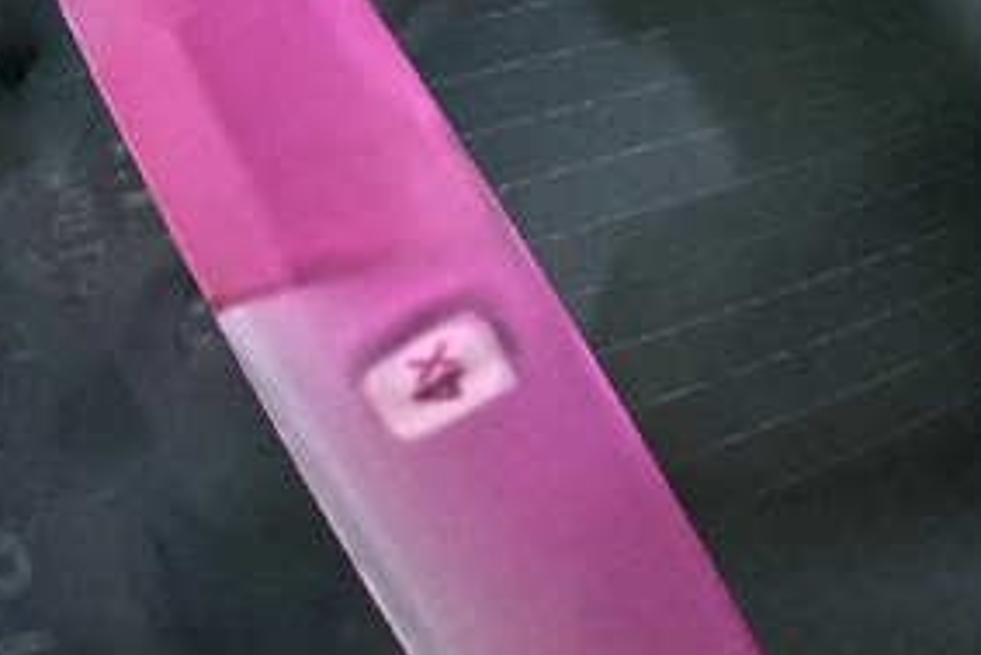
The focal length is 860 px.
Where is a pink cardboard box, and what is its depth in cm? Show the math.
Pixel: (320, 109)
Endpoints: (303, 478), (571, 321)
Size in pixels = sqrt((571 - 303)^2 + (478 - 321)^2) = 311 px
Physical size: about 5.3 cm
Depth = focal length * physical size / size in pixels = 860 * 5.3 / 311 = 14.7 cm
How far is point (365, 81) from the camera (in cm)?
15.2
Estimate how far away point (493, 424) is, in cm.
14.0
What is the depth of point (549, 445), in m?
0.138
